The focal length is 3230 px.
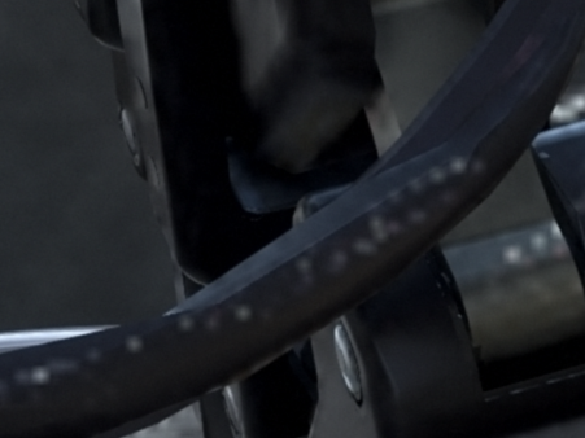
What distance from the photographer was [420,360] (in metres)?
0.234

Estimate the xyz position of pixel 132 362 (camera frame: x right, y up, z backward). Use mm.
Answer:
(-7, -6, -141)

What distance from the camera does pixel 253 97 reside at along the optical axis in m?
0.263

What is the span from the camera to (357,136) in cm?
26.7

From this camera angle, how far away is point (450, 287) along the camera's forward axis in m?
0.238

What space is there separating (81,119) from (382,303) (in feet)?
1.137

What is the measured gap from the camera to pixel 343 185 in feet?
0.807

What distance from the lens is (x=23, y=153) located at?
1.883ft

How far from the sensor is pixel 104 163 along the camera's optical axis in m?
0.570

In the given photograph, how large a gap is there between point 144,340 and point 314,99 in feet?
0.360

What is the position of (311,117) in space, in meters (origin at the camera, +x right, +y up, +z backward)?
(0.002, 0.008, -0.256)

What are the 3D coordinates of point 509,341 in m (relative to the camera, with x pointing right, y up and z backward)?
(0.016, -0.009, -0.237)

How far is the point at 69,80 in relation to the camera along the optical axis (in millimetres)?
586

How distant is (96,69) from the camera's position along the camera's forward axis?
0.588 metres
